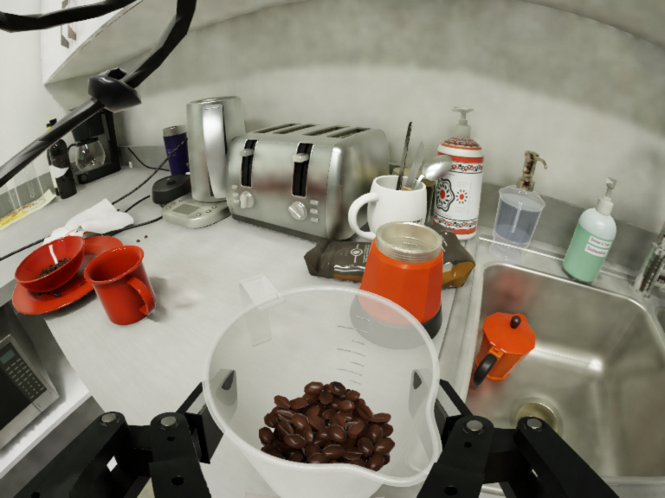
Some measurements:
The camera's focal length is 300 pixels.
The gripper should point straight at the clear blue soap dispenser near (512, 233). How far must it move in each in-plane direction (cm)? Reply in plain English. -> 29.7 centimetres to the right and 5.1 centimetres up, then it's aligned.
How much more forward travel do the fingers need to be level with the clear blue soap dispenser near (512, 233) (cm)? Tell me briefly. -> 31.5 centimetres from the fingertips.
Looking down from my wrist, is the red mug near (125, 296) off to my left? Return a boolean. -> true
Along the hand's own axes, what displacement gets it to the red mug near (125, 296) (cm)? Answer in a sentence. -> In the end effector's own frame, reaching the red mug near (125, 296) takes a move of 25.3 centimetres to the left, 2.1 centimetres down and 18.7 centimetres forward.
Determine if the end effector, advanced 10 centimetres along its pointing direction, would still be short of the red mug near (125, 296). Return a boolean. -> true
